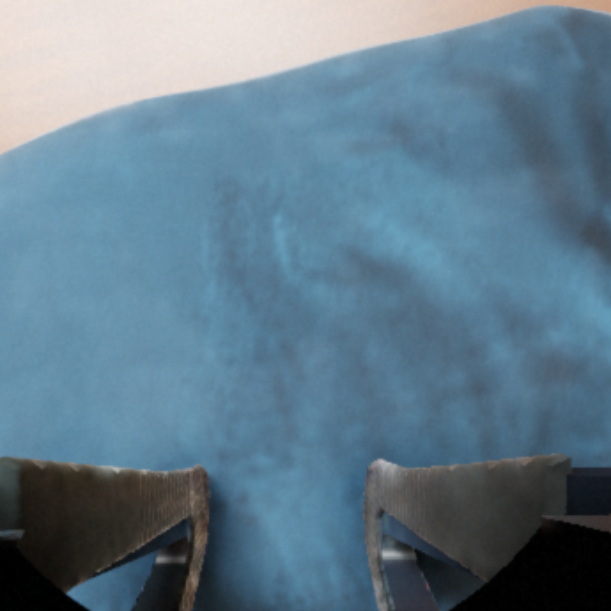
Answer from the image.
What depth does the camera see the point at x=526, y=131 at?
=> It's roughly 90 millimetres from the lens.
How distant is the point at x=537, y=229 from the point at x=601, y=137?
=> About 23 millimetres, straight-line.
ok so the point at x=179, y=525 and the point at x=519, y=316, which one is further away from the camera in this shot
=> The point at x=519, y=316 sits farther back.
